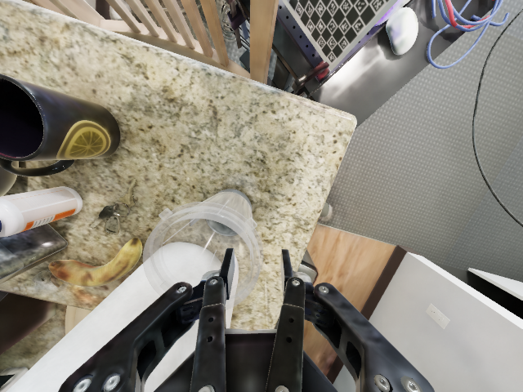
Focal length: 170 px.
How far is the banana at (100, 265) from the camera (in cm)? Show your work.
Actual span ~ 13.9 cm
Endpoints: (58, 278), (141, 254)
Span in pixels = sqrt((141 - 58)**2 + (278 - 254)**2) = 86 px
Depth = focal length * actual span / span in pixels = 170 * 13.9 / 86 = 27.5 cm
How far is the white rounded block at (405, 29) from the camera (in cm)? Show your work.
Actual span ~ 7.5 cm
Endpoints: (388, 35), (418, 26)
Span in pixels = sqrt((418 - 388)**2 + (35 - 26)**2) = 31 px
Depth = focal length * actual span / span in pixels = 170 * 7.5 / 31 = 41.1 cm
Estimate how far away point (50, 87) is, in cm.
25.2
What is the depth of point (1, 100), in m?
0.190
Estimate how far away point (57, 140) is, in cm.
18.7
